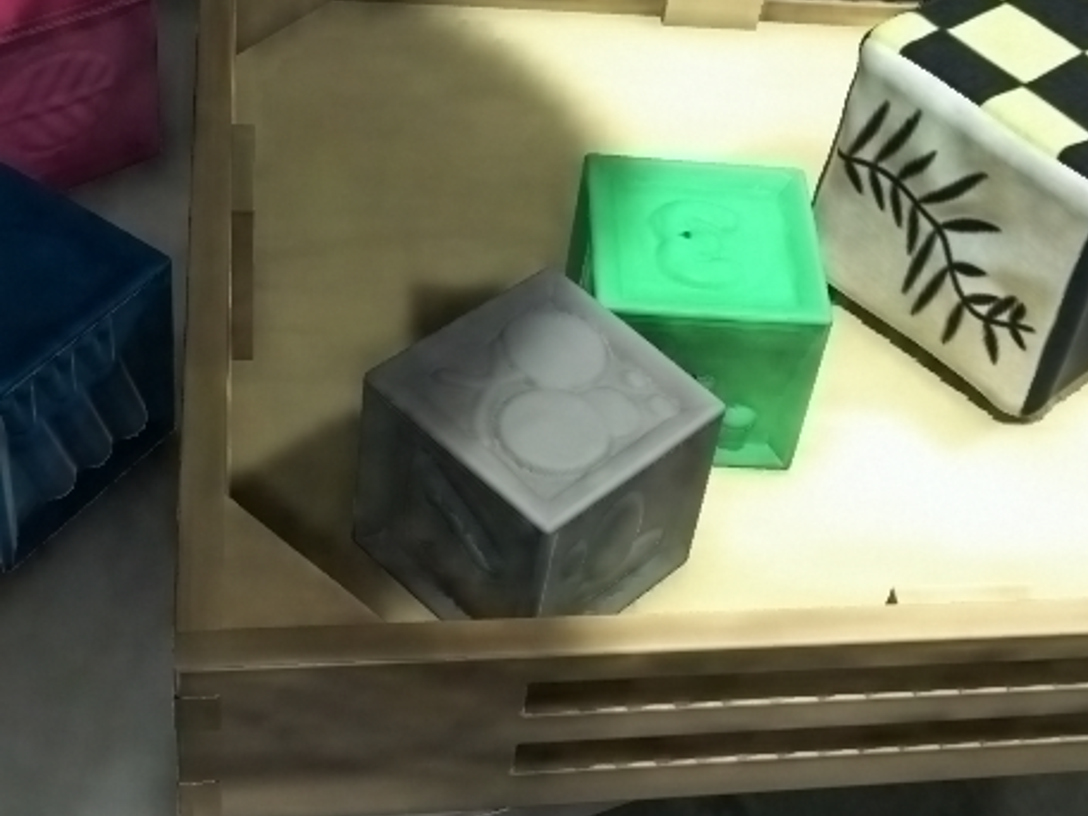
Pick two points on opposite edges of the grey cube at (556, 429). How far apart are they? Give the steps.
Actual size ≈ 7.5 cm
Opposite edges: (417, 600), (636, 332)
Apparent size = √((636 − 417)² + (600 − 332)²) = 346 px
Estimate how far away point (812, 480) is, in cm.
45.1
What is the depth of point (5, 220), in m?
0.395
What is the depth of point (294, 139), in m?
0.504
